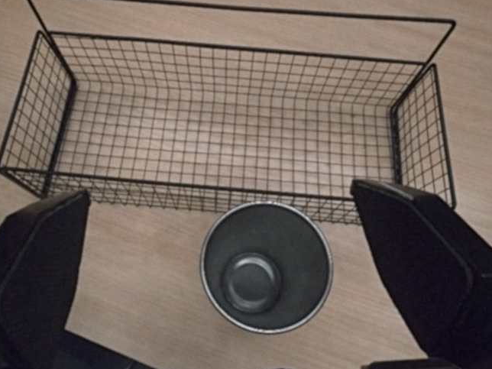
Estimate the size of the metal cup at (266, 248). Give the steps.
Real span: about 8.5 cm
Endpoints: (266, 200), (266, 334)
Span in pixels = 334 - 200 = 134 px
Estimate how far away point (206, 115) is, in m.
0.38
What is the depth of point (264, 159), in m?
0.37
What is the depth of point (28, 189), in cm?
31.5
